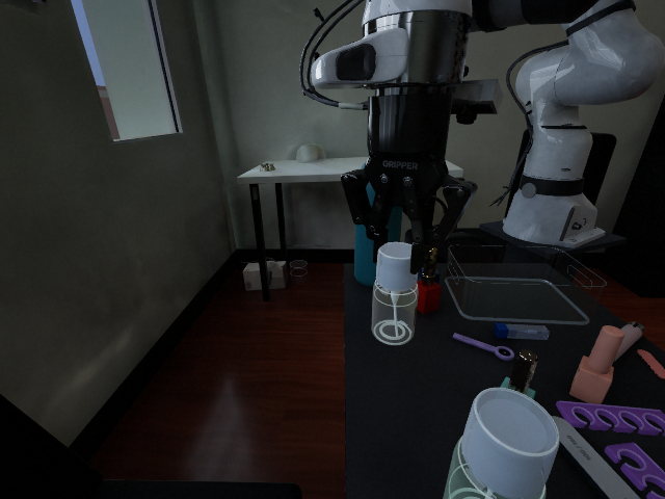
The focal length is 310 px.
Query: What is the distance between the camera and the clear pump bottle at (x=398, y=283)? Give it in cm.
Result: Roughly 33.6 cm.
Query: distance camera the pink nail polish bottle at (x=592, y=383)
Give it in cm.
Result: Roughly 31.0 cm.
Query: Which is nearest the camera out of the surface at (x=49, y=88) and the purple toe separator at (x=614, y=417)?
Result: The purple toe separator at (x=614, y=417).
Query: I want the one farther from the camera, the surface at (x=308, y=277) or the clear plastic tray at (x=540, y=292).
Result: The surface at (x=308, y=277).
